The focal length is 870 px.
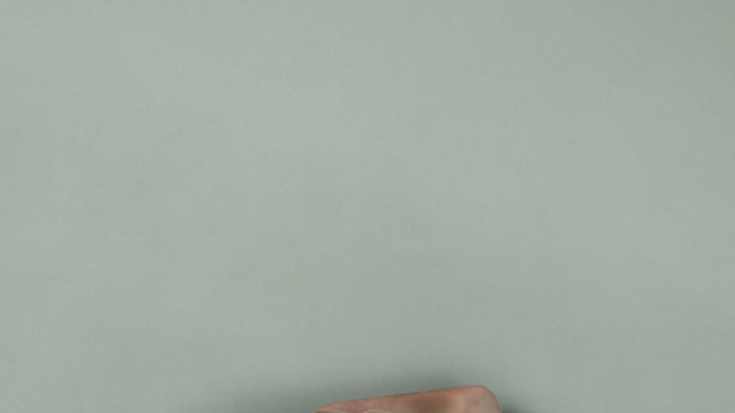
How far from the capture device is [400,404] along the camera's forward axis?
0.15 m

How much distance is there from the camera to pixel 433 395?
0.506ft

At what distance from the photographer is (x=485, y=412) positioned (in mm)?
153

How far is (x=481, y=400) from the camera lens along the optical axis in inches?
6.04

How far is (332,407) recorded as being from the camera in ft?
0.50

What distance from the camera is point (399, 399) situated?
0.505 ft

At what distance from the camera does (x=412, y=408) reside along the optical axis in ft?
0.50
